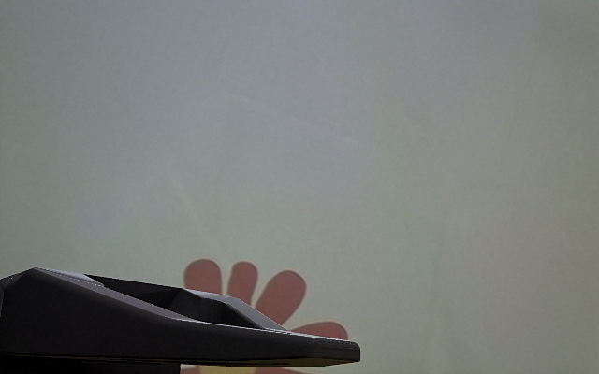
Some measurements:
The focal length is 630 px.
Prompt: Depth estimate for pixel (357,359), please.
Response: Roughly 12.0 centimeters

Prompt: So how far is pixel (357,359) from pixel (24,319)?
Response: Roughly 7.5 centimeters

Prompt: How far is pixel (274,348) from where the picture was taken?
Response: Roughly 11.6 centimeters

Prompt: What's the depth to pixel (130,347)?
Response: Roughly 12.8 centimeters

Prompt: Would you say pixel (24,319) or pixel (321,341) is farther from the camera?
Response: Pixel (24,319)

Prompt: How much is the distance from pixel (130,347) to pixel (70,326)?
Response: Roughly 1.7 centimeters

